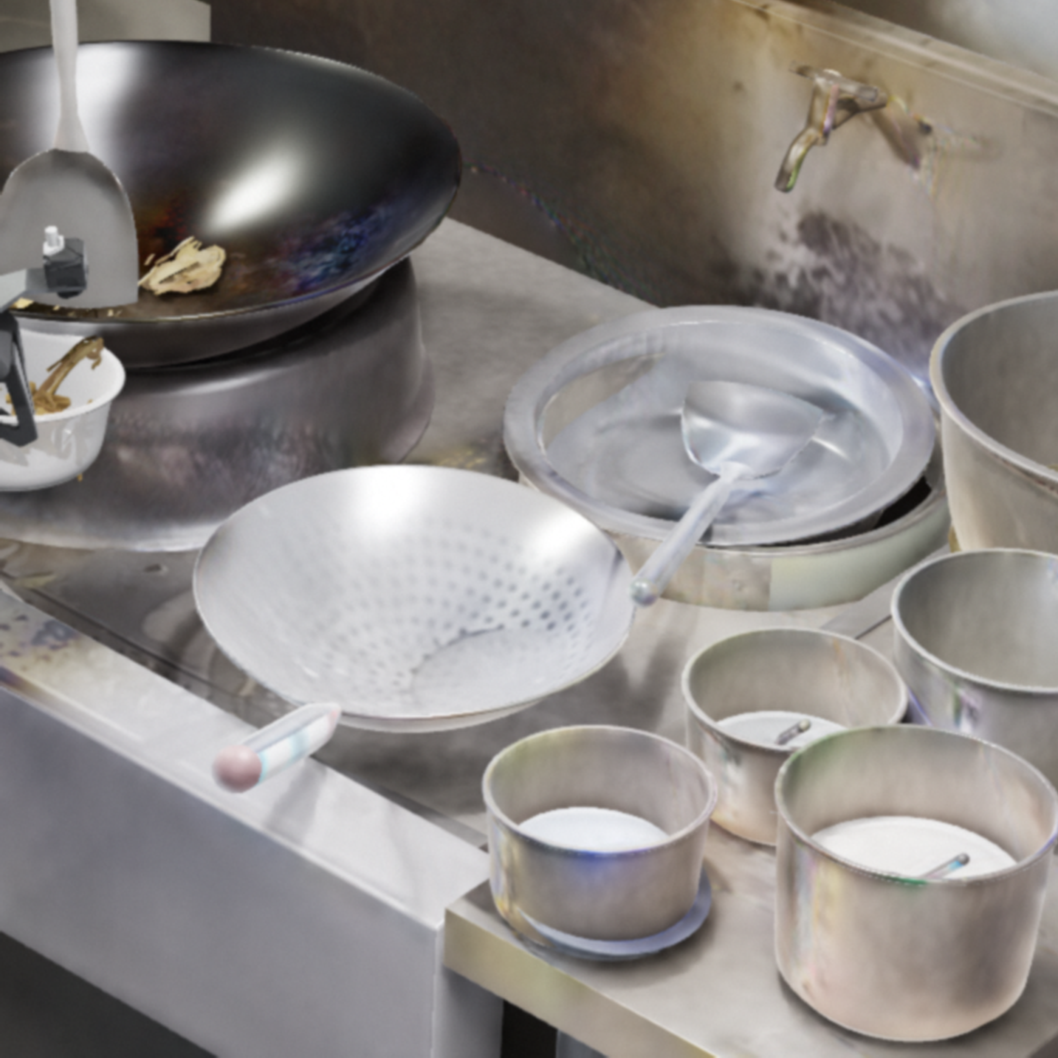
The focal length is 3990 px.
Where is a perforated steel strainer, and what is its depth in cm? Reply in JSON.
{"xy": [304, 600], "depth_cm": 259.6}
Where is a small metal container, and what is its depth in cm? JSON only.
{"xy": [556, 865], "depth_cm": 223.4}
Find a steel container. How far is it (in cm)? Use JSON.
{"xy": [848, 807], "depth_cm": 230.2}
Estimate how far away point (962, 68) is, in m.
2.814
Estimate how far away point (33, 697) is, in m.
2.488
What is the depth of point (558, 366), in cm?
286.5
